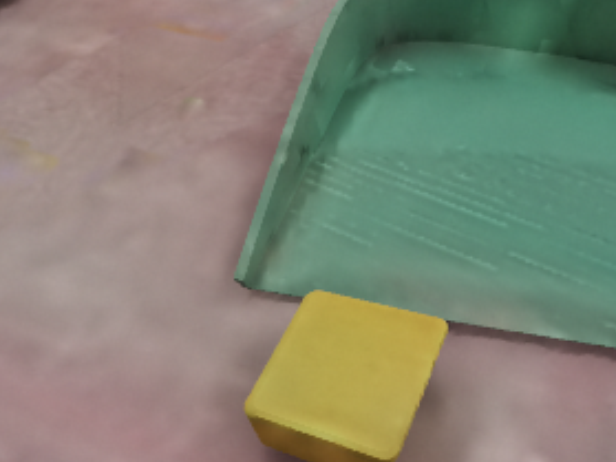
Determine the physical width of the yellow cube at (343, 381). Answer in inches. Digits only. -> 1.3
